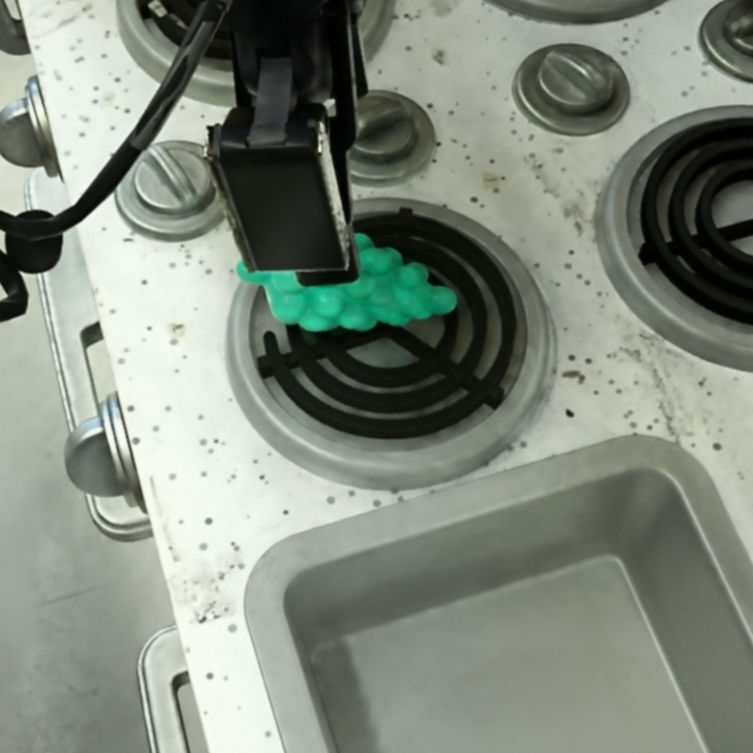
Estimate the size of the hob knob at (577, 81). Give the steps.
Real span ≈ 3.5 cm
Opposite edges: (537, 73), (612, 88)
Apparent span = √((612 - 537)² + (88 - 73)²) = 76 px
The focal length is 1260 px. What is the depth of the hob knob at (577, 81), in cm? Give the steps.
Distance from the camera = focal length · real span / apparent span = 1260 · 3.5 / 76 = 58.0 cm
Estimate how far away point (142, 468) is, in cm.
49.8
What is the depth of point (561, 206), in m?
0.555
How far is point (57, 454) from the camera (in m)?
1.127
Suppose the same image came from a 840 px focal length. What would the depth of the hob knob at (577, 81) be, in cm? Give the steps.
Distance from the camera = focal length · real span / apparent span = 840 · 3.5 / 76 = 38.7 cm
